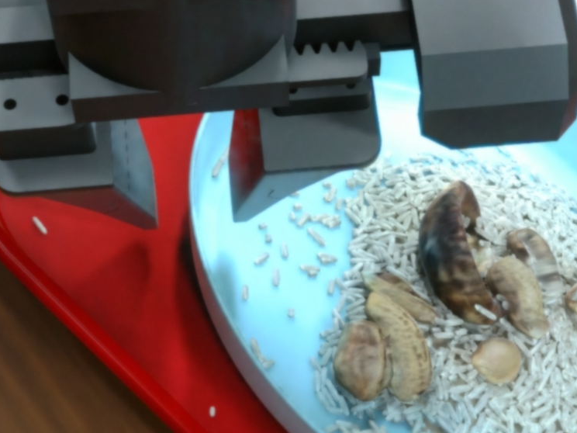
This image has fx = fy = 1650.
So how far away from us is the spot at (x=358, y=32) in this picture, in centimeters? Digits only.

39.1

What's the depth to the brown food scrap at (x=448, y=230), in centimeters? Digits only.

48.5

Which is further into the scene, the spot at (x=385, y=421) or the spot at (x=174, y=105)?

spot at (x=385, y=421)

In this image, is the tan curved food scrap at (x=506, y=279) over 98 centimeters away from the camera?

No

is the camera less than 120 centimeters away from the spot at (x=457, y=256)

Yes

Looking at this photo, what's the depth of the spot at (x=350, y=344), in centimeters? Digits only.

46.7

